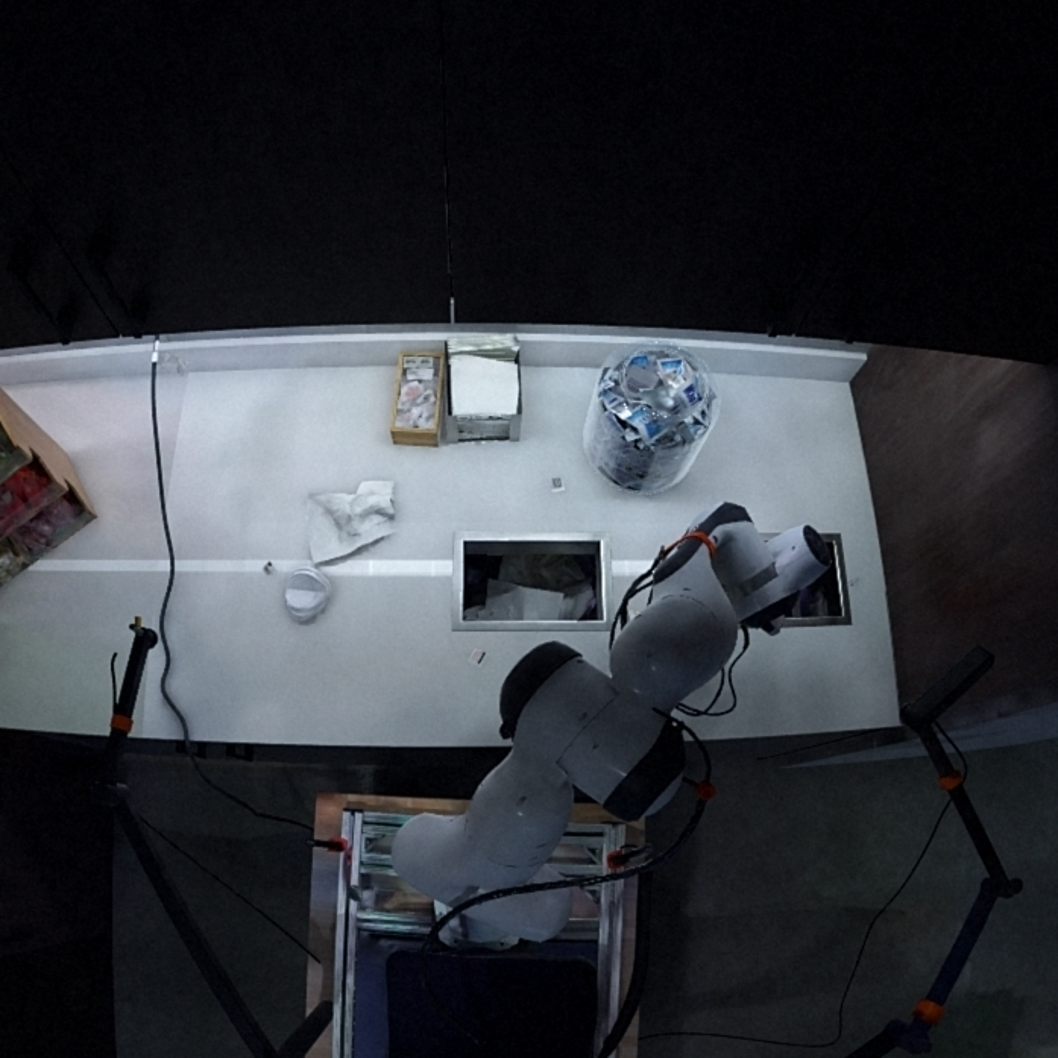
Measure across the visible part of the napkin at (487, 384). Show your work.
Real span ≈ 12.2 cm
Opposite edges: (452, 384), (519, 384)
Span in pixels = 519 - 452 = 67 px
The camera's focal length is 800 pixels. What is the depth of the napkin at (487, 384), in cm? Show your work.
Distance = focal length × real span / span in pixels = 800 × 12.2 / 67 = 145.7 cm
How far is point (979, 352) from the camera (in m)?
0.920
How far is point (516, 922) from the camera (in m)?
0.951
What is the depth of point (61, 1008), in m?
1.559
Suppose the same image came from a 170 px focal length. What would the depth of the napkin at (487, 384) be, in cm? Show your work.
Distance = focal length × real span / span in pixels = 170 × 12.2 / 67 = 31.0 cm
